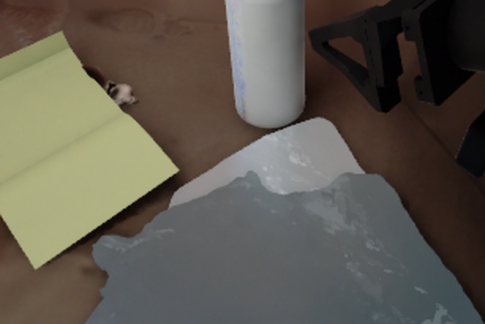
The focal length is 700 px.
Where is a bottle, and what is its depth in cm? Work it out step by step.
Location: (264, 75)
Endpoints: (231, 47), (304, 47)
Apparent size = 304 - 231 = 73 px
Physical size ≈ 6.2 cm
Distance = focal length × physical size / apparent size = 700 × 6.2 / 73 = 59.5 cm
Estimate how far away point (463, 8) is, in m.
0.42
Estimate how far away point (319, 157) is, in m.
0.61
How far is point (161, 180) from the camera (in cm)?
57.2
